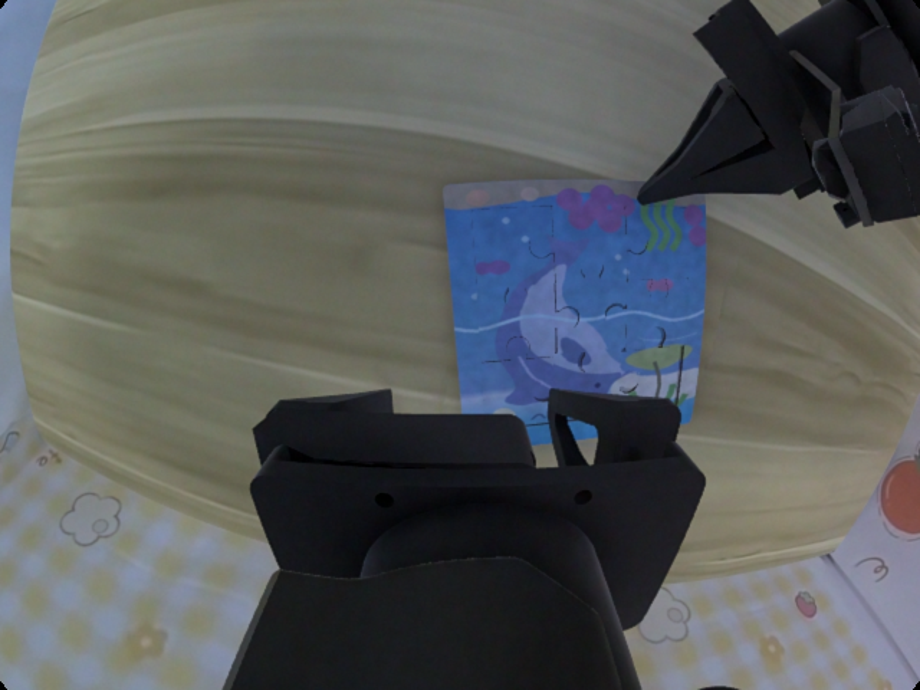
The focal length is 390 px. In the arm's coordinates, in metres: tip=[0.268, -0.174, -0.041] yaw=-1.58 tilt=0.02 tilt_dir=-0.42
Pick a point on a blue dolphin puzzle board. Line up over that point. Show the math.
Blue dolphin puzzle board: at (466, 352)
Spot straight below the gripper: (468, 377)
Offset right in the image ≈ -0.002 m
Offset up in the image ≈ 0.014 m
Image right, in the arm's axes = (cos(yaw), sin(yaw)) = (cos(-1.58), sin(-1.58)) = (-0.009, -1.000)
Image up, in the arm's axes = (-sin(yaw), cos(yaw)) = (1.000, -0.009)
Move = offset right × image right + offset up × image up = -0.002 × (-0.009, -1.000) + 0.014 × (1.000, -0.009) = (0.014, 0.002) m
Goal = tip + move = (0.268, -0.174) + (0.014, 0.002) = (0.282, -0.172) m
Distance to move = √(0.014² + 0.002²) = 0.014 m
Lined up to begin with (within 0.02 m)? 0.014 < 0.02, so yes
